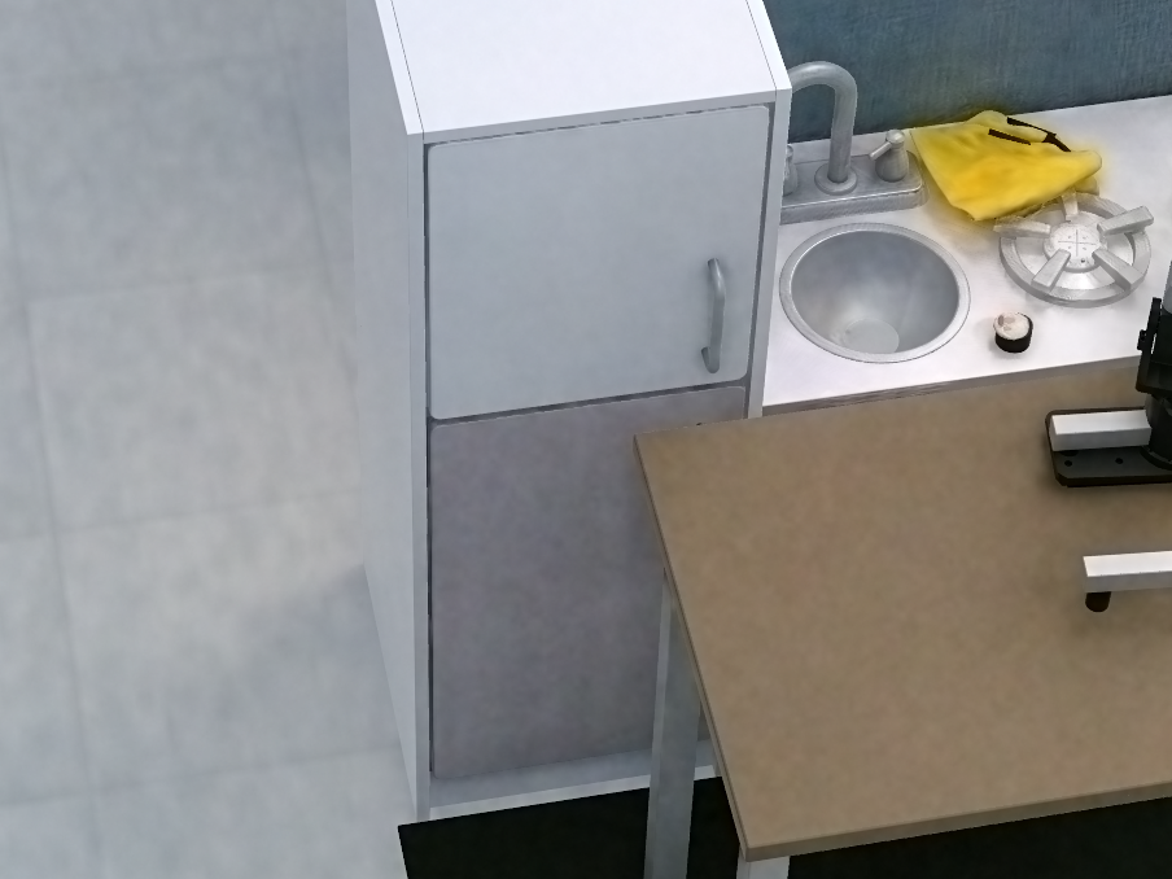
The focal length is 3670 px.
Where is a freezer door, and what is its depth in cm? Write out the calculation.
Location: (597, 245)
Endpoints: (426, 282), (758, 242)
Apparent size = √((758 − 426)² + (282 − 242)²) = 334 px
True size ≈ 26.0 cm
Distance from the camera = focal length × true size ÷ apparent size = 3670 × 26.0 ÷ 334 = 285.7 cm
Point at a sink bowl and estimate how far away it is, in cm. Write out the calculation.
Location: (827, 284)
Endpoints: (779, 293), (969, 293)
Apparent size = 969 − 779 = 190 px
True size ≈ 16.1 cm
Distance from the camera = focal length × true size ÷ apparent size = 3670 × 16.1 ÷ 190 = 311.0 cm
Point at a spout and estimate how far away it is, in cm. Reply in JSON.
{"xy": [810, 77], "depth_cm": 304.2}
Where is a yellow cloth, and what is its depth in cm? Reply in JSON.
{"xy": [991, 166], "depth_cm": 315.8}
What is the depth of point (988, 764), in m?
2.659
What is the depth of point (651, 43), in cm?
275.1
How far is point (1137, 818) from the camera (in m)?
3.358
